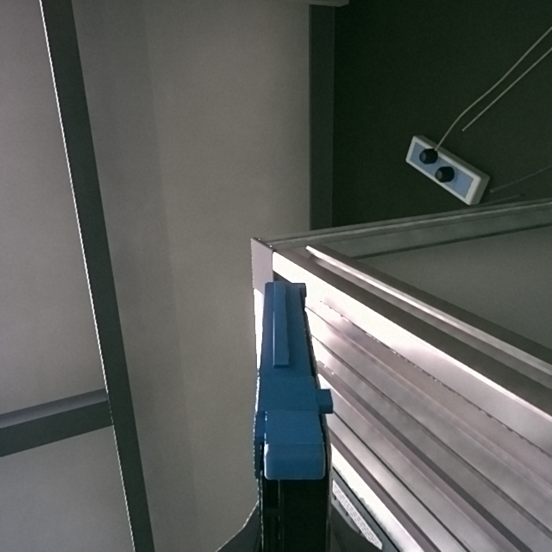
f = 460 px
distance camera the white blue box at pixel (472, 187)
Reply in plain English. Seen from the camera, the white blue box at pixel (472, 187) lies at a depth of 110 centimetres.
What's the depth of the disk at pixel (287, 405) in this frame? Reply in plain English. The distance between the lens and the disk at pixel (287, 405) is 14 centimetres.
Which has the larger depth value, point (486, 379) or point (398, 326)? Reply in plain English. Of the two, point (486, 379) and point (398, 326), the farther is point (398, 326).
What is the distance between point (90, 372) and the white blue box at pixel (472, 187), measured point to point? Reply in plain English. As the crow flies, point (90, 372) to the white blue box at pixel (472, 187) is 129 centimetres.
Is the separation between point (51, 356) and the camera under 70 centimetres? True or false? false
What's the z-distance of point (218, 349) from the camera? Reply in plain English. The picture puts point (218, 349) at a depth of 172 centimetres.
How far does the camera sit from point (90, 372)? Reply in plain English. Along the camera's viewing axis, point (90, 372) is 153 centimetres out.
